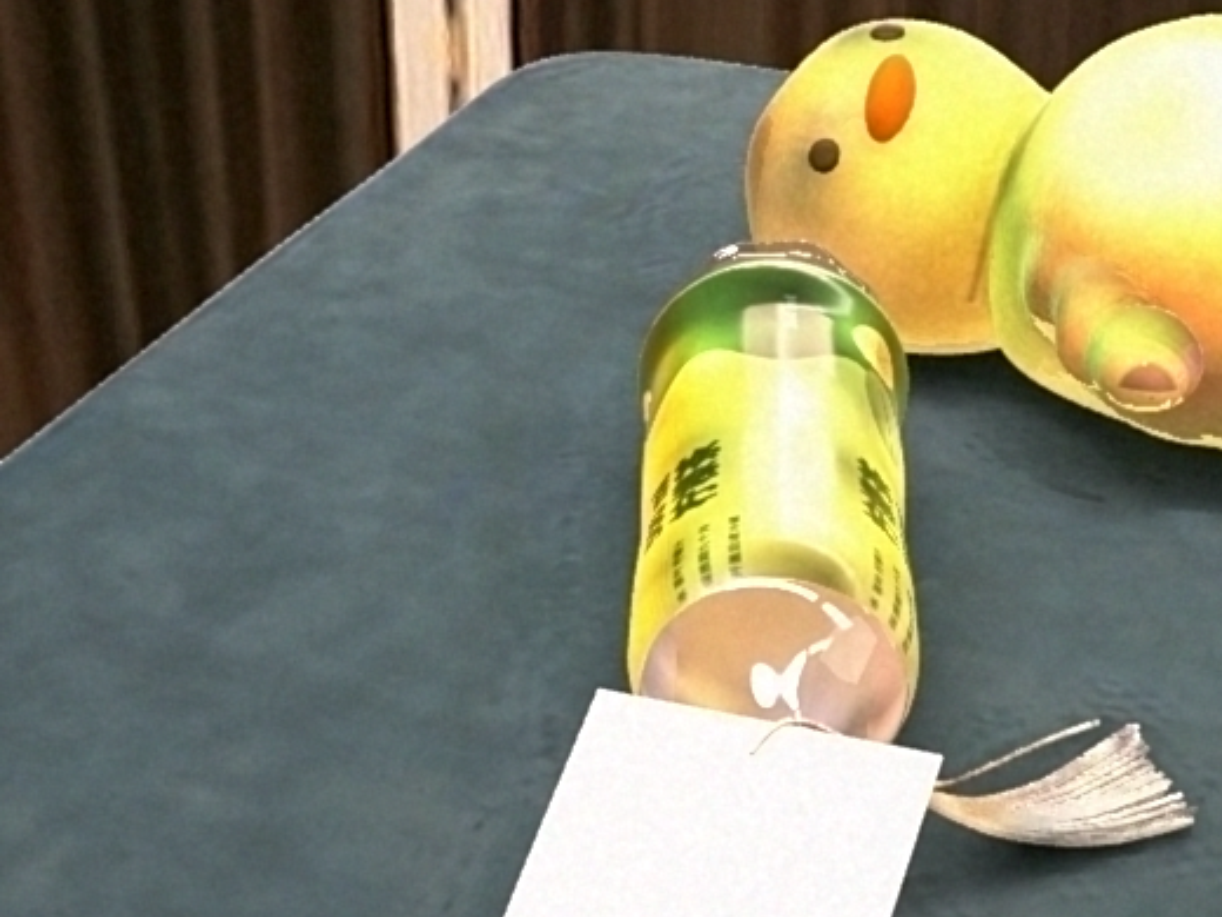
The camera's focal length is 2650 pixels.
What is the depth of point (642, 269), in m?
0.806
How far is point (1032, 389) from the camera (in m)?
0.744
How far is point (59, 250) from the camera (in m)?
1.246
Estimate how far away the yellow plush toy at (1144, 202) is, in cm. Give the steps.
Actual size ≈ 11.0 cm
Edges: (1077, 401), (1207, 16)
Size in pixels = sqrt((1207 - 1077)^2 + (401 - 16)^2) = 406 px
Depth = focal length * actual size / size in pixels = 2650 * 11.0 / 406 = 71.8 cm
